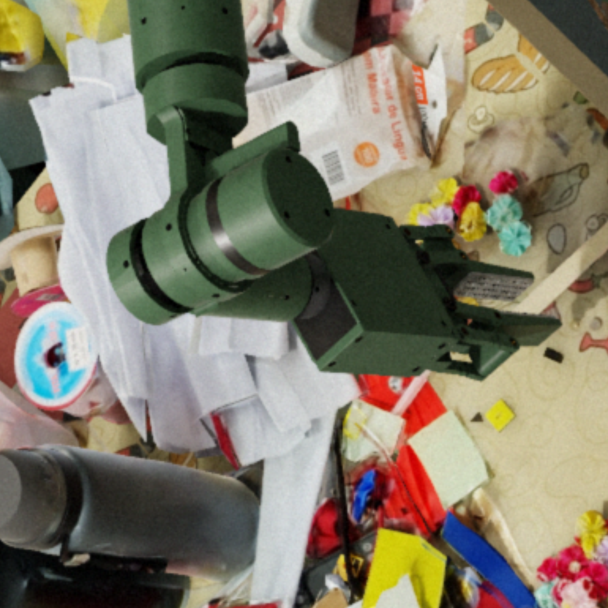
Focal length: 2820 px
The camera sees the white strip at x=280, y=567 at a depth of 187 cm.
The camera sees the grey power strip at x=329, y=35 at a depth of 190 cm.
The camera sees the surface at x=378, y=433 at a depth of 186 cm.
